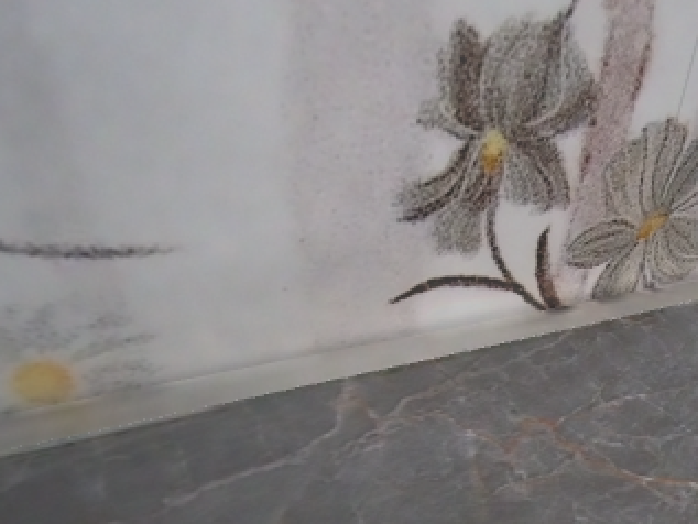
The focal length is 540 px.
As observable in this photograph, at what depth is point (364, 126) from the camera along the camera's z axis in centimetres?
22.6

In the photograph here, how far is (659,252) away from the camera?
0.935 feet

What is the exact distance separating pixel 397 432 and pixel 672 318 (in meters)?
0.15

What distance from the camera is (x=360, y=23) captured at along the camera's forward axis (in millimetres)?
210

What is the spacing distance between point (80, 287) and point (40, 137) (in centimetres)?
5.2

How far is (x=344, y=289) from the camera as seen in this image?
0.26m

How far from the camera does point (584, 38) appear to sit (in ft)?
0.74

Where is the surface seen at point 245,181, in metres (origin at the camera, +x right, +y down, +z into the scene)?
(-0.032, -0.026, 0.227)

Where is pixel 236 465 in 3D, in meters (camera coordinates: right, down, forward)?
(-0.035, 0.071, 0.193)

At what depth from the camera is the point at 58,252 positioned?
0.744 feet

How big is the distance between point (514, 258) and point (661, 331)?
0.08m

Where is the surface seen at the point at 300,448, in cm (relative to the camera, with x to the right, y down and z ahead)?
(-1.4, 6.8, 19.6)

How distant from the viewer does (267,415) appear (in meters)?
0.21

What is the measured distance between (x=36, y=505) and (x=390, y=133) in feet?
0.56

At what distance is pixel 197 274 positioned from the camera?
0.786 ft

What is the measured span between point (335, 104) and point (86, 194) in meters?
0.09

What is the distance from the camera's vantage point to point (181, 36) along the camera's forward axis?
0.20m
